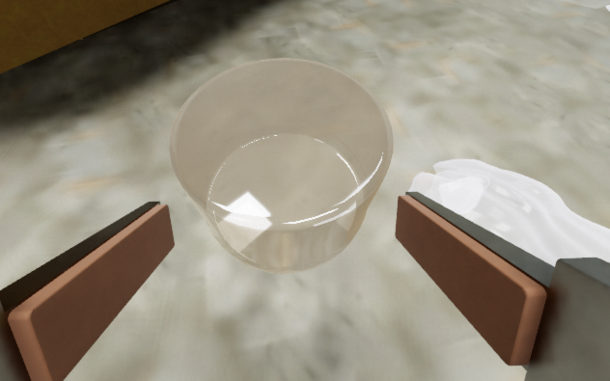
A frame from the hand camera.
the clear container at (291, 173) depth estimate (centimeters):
9
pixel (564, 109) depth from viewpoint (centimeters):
20
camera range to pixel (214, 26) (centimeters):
24
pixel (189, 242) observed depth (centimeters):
14
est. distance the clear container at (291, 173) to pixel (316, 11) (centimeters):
25
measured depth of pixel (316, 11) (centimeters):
26
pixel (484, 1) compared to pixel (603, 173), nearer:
pixel (603, 173)
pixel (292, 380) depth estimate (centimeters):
11
